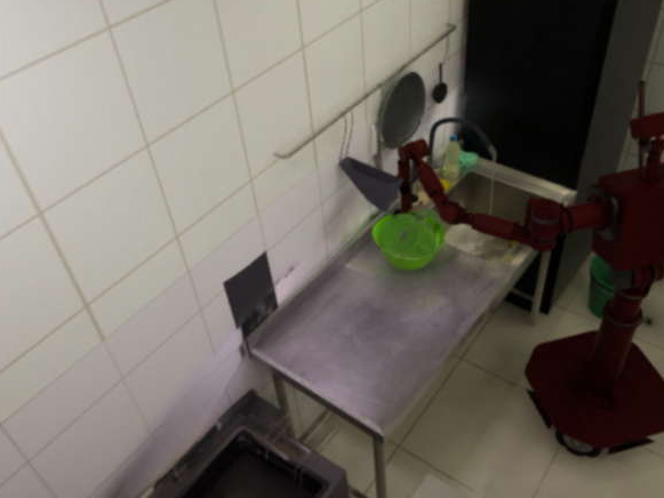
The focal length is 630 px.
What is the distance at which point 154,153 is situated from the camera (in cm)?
158.7

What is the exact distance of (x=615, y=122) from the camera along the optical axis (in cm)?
290.5

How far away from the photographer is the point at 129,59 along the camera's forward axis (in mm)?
1428

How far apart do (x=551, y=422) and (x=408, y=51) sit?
168.7cm

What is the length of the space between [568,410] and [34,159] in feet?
7.605

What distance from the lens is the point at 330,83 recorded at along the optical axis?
208.4 centimetres

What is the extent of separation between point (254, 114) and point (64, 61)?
62.2 cm

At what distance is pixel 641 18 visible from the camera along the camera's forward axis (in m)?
2.575

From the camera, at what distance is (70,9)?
1273 mm

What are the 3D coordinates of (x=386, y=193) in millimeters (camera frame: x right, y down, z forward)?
(191, -194, 2201)

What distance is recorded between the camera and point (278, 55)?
182.5cm

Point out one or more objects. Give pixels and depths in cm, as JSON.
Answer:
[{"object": "dark grey hanging container", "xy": [381, 183], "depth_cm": 218.6}, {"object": "translucent container", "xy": [428, 240], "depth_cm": 243.5}, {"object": "hanging pan", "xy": [402, 103], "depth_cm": 251.2}]

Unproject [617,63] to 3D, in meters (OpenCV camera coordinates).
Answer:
(1.159, -0.754, 2.543)

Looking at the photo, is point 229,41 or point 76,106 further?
point 229,41

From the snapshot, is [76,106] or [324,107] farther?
[324,107]

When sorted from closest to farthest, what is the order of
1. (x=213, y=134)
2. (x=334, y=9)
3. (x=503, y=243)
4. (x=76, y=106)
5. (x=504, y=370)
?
1. (x=76, y=106)
2. (x=213, y=134)
3. (x=334, y=9)
4. (x=503, y=243)
5. (x=504, y=370)

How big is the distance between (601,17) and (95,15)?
1.789 m

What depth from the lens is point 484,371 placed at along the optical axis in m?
3.174
